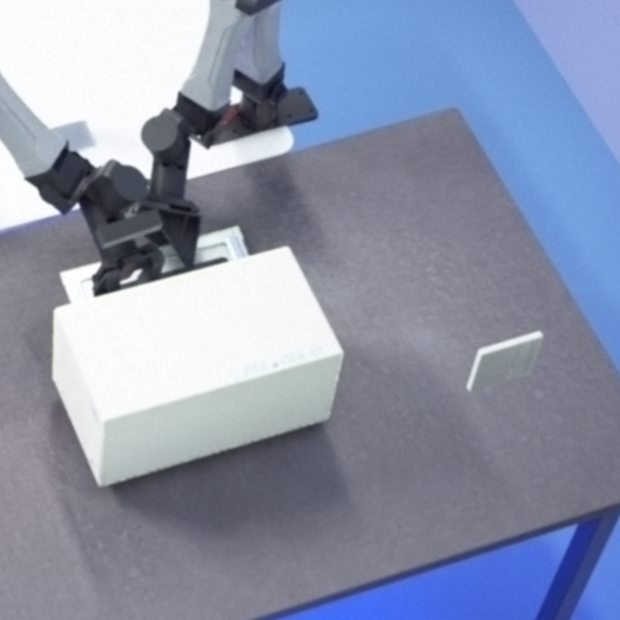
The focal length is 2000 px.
Estimate the camera's range to the surface at (546, 61). -> Approximately 4.56m.
Please compute the straight-line distance between the surface at (83, 294) and the surface at (516, 294). -> Approximately 0.69m.
What's the camera depth reading for the toaster oven seen at (161, 377)? -> Approximately 2.76m.
how far is the surface at (395, 556) from the toaster oven seen at (161, 377) in real life -> Approximately 0.43m.
What depth does the camera see the surface at (93, 268) at? -> Approximately 3.03m.
Please tell me the depth of the surface at (577, 21) as seen from the camera. -> Approximately 4.42m.
